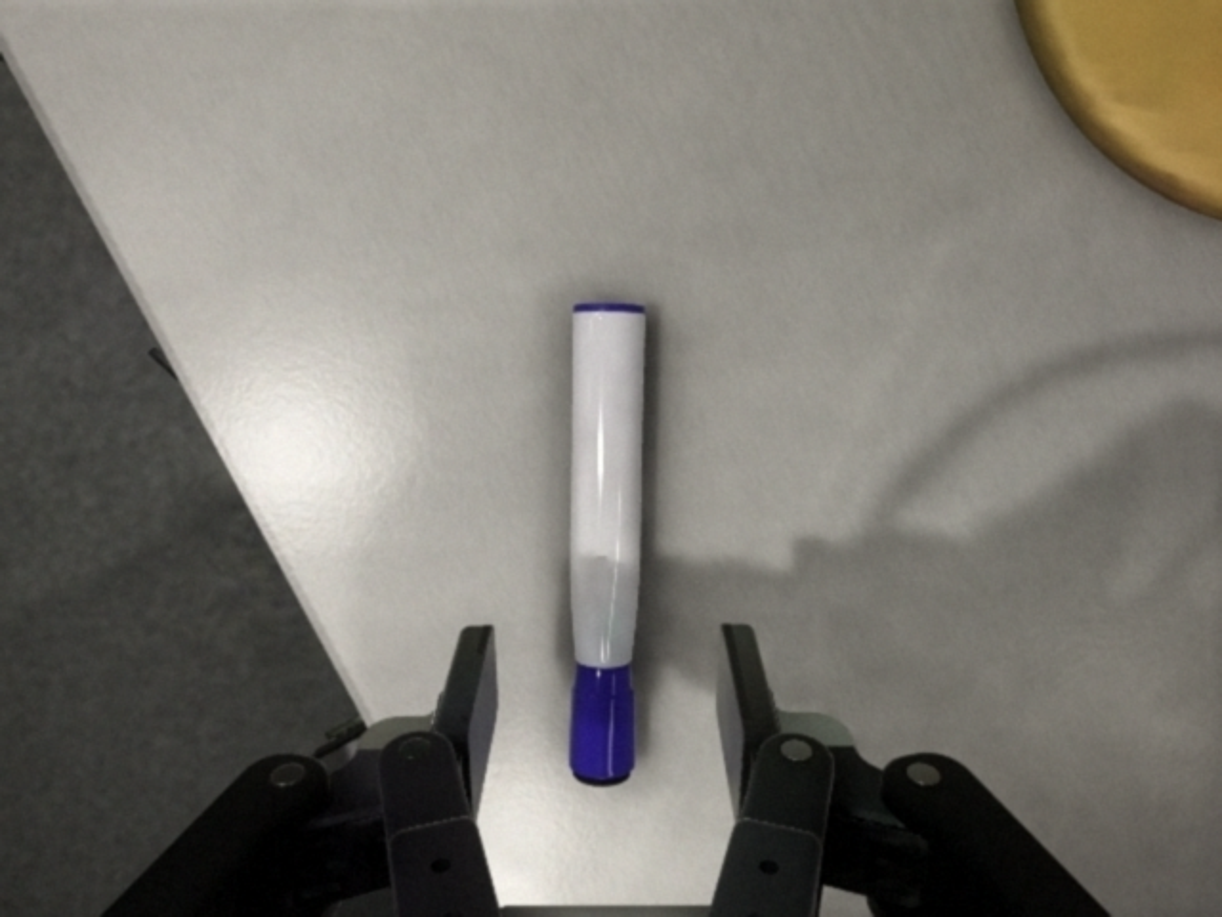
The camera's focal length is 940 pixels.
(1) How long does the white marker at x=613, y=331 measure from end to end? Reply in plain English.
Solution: I'd put the white marker at x=613, y=331 at 95 millimeters.
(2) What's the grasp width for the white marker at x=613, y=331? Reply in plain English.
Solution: That'd be about 18 millimeters.
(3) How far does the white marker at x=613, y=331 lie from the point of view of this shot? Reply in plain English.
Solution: 239 millimeters, roughly.
